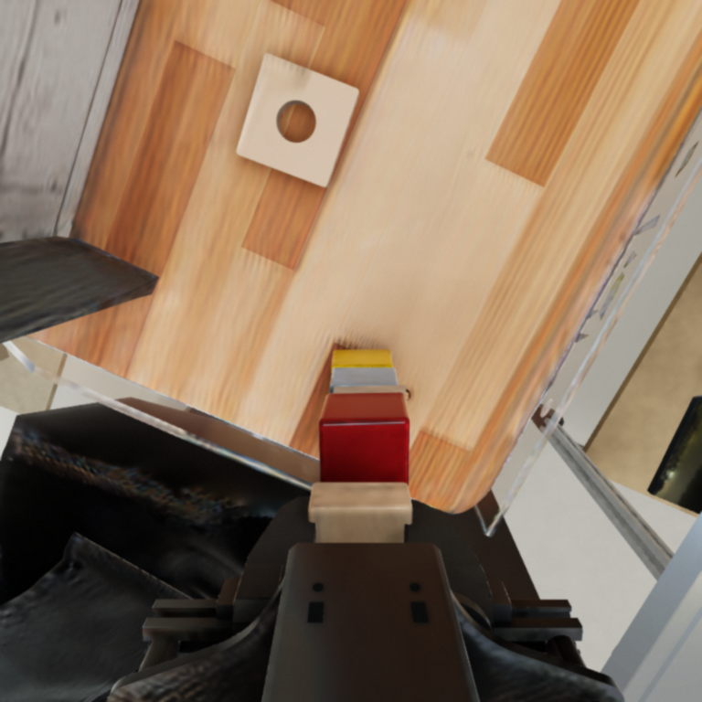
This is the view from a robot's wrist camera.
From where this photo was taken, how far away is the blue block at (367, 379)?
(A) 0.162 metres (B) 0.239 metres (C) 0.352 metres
B
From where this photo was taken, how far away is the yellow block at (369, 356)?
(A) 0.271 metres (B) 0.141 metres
A
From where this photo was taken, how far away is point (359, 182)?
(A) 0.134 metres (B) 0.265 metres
B
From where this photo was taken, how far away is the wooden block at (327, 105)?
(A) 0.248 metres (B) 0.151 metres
A
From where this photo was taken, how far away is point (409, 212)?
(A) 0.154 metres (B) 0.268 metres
B
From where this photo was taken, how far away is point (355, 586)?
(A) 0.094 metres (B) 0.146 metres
A
